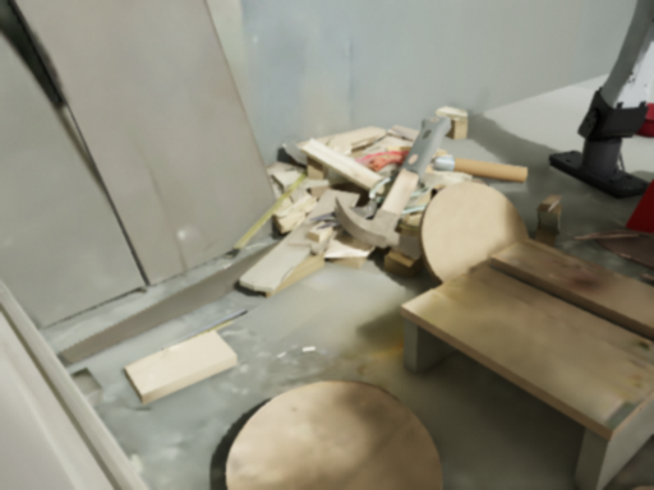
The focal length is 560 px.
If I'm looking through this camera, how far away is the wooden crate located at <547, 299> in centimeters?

approximately 58.9 cm

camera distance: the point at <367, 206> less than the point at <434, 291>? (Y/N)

N

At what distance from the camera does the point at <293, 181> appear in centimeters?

approximately 93.4 cm

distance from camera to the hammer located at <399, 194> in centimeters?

approximately 81.6 cm

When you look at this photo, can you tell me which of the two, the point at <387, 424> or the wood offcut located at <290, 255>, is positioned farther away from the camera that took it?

the wood offcut located at <290, 255>

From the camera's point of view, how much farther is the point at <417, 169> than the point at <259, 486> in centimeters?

approximately 41.7 cm

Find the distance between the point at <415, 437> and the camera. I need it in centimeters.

approximately 48.4 cm

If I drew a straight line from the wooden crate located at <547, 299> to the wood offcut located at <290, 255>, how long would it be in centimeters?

approximately 33.7 cm

